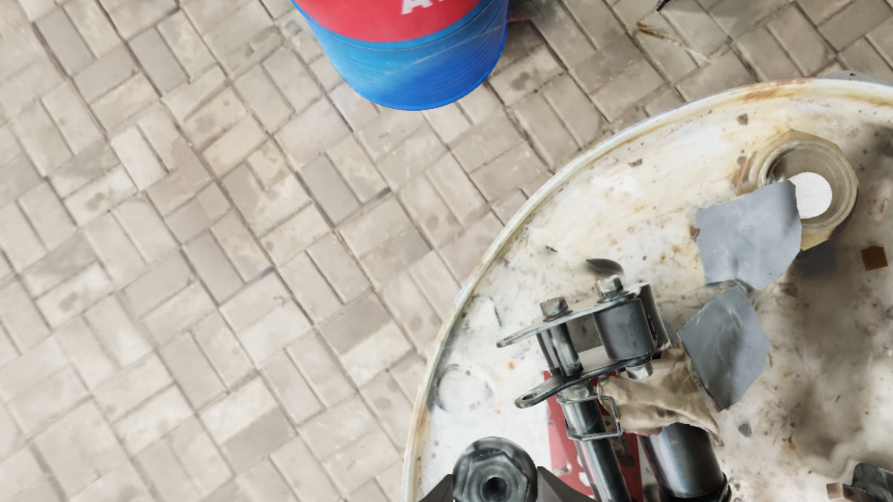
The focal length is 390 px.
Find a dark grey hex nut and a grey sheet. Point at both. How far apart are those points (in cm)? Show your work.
Dark grey hex nut: at (510, 488), depth ≈ 15.5 cm
Grey sheet: at (744, 252), depth ≈ 28.0 cm
Difference in the image plane ≈ 20.7 cm
Depth difference = 28.0 - 15.5 = 12.5 cm
Straight-line distance = √(difference in the image plane² + depth difference²) = √(20.7² + 12.5²) = 24.2 cm
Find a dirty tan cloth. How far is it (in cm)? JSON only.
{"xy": [644, 413], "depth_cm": 23.5}
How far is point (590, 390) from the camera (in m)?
0.223
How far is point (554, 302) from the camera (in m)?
0.222
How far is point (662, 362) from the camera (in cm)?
23.2
